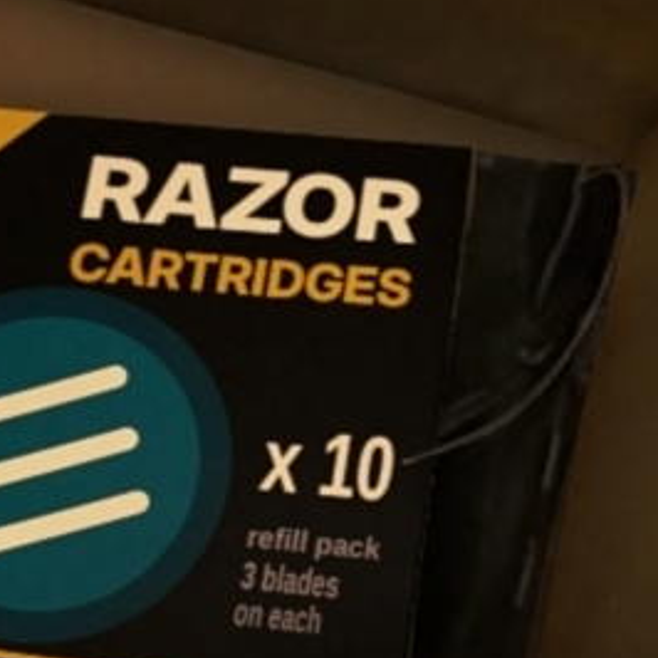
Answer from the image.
Q1. So how far away from us is the razor cartridge box at 295,399 in this picture? Answer in millimeters.
A1. 216

Q2. Need the closer of the point at 204,268 and the point at 171,48 to the camera.
A2. point at 204,268

Q3. Measure the straight-line distance from the point at 369,236 to the point at 216,236. Answer in millimeters.
A3. 25

Q4. Checking: how far is the point at 327,585 from the razor cartridge box at 295,399? Answer in millimeters.
A4. 30

Q5. How far is the point at 369,236 from where the picture was taken? Answer in millimeters.
A5. 224

Q6. What is the distance between the camera and the point at 322,411? Answer in millimeters.
A6. 215

Q7. Distance of the point at 216,236 from the lens? Answer in millimeters.
A7. 226

Q8. what depth is the point at 179,374 at
Answer in millimeters.
A8. 219

